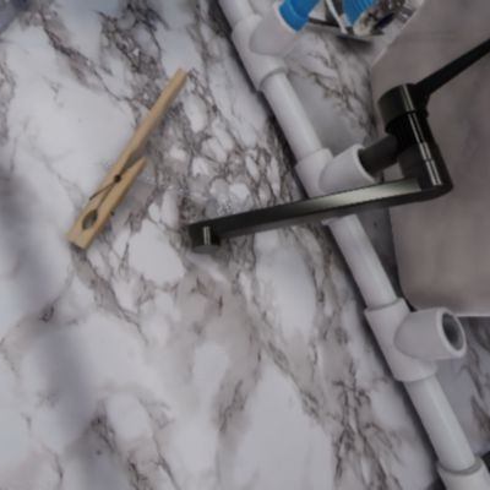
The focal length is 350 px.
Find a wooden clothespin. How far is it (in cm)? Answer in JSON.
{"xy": [119, 189], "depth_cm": 28.3}
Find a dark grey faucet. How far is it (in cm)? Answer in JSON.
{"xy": [412, 151], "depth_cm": 25.1}
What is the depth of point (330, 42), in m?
0.39
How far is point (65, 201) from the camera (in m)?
0.29
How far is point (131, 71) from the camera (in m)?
0.33
